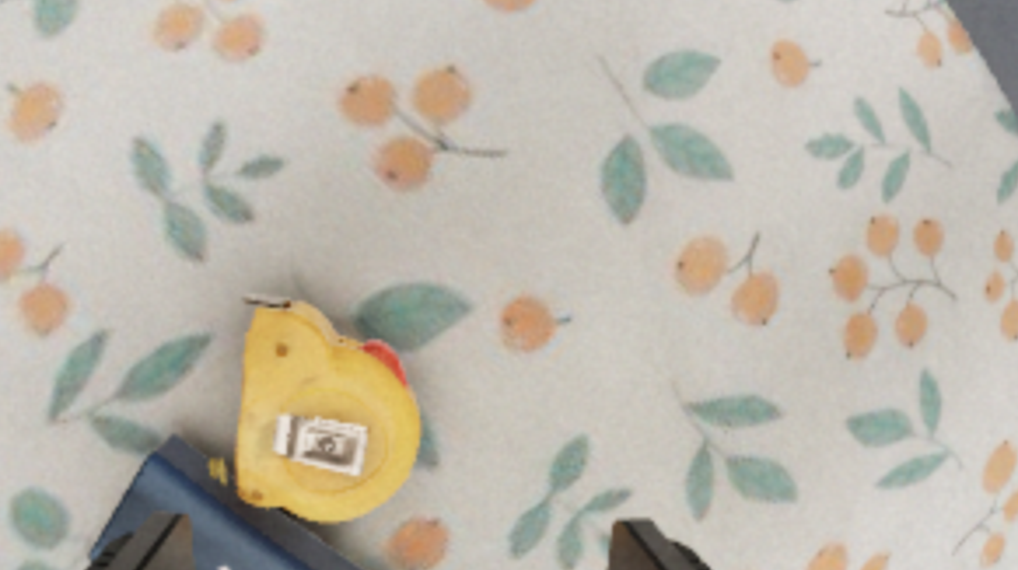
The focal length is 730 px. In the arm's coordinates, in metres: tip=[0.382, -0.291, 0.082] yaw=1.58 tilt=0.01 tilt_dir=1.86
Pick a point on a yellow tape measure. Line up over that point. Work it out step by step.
Yellow tape measure: pixel (292, 452)
Going straight down, the gripper lands at: (396, 426)
Error right in the picture ≈ -0.036 m
Error up in the picture ≈ -0.010 m
Picture right, in the arm's axes = (cos(yaw), sin(yaw)) = (cos(1.58), sin(1.58)) = (-0.009, 1.000)
Picture up, in the arm's axes = (-sin(yaw), cos(yaw)) = (-1.000, -0.009)
Move = error right × picture right + error up × picture up = -0.036 × (-0.009, 1.000) + (-0.010) × (-1.000, -0.009) = (0.010, -0.036) m
New position = tip + move = (0.382, -0.291) + (0.010, -0.036) = (0.392, -0.327) m
Length of the move = √(0.010² + (-0.036)²) = 0.037 m
Lined up already (within 0.02 m)? 0.037 ≥ 0.02, so no
